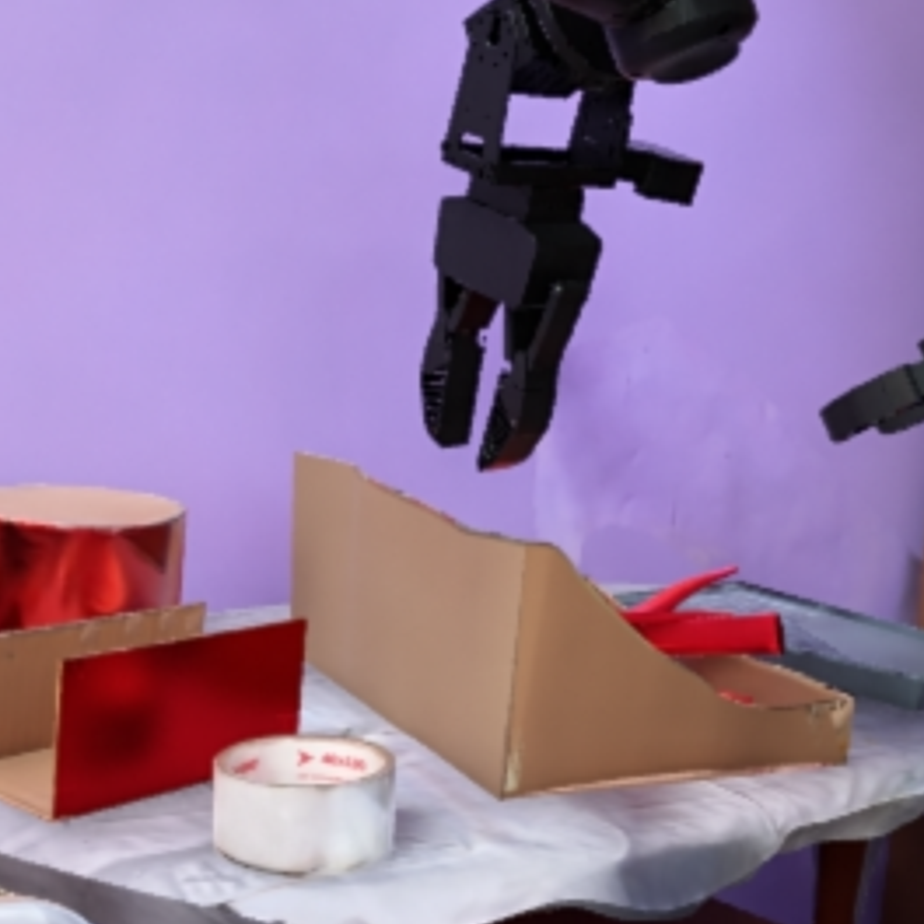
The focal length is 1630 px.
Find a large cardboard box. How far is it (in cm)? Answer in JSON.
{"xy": [439, 596], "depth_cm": 92.4}
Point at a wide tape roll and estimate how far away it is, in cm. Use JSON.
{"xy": [271, 806], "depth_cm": 74.9}
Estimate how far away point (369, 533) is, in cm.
100.6
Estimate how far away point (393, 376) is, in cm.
134.4
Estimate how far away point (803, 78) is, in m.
1.64
